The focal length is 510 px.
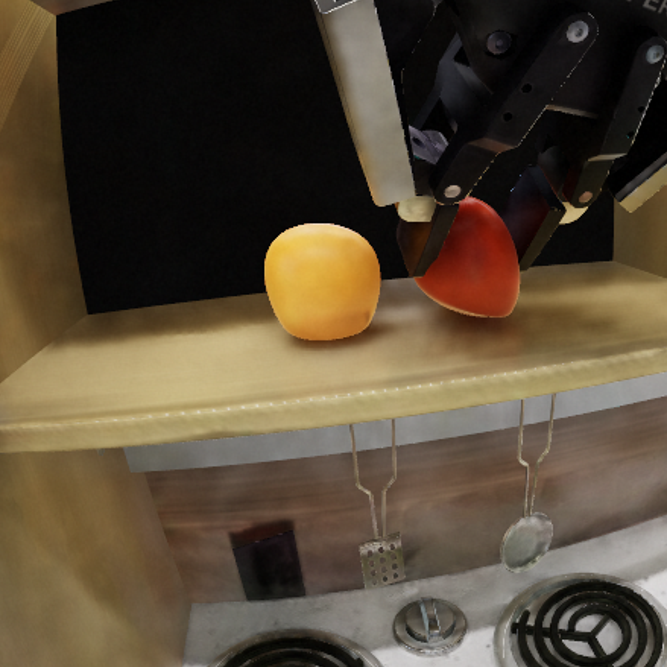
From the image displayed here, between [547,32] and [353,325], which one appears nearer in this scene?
[547,32]

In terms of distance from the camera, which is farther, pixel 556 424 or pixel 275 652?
pixel 556 424

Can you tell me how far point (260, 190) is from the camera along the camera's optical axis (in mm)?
246

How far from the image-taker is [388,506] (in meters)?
0.341

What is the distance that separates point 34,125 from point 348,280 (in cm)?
17.1

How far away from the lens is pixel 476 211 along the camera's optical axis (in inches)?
6.42

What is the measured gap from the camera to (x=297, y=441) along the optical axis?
11.44 inches

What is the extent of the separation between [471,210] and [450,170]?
0.129 ft

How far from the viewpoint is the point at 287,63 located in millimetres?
228

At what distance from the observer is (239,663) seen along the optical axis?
0.285 m

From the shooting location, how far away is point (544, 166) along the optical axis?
15.4 cm

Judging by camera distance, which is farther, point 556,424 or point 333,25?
point 556,424

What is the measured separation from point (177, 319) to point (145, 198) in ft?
0.225

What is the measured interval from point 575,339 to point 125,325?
0.191 metres

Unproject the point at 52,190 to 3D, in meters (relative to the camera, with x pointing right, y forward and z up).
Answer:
(-0.140, 0.220, 0.070)

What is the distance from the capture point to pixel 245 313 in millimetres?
225

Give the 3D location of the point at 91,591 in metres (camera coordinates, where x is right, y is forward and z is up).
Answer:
(-0.118, 0.205, -0.124)
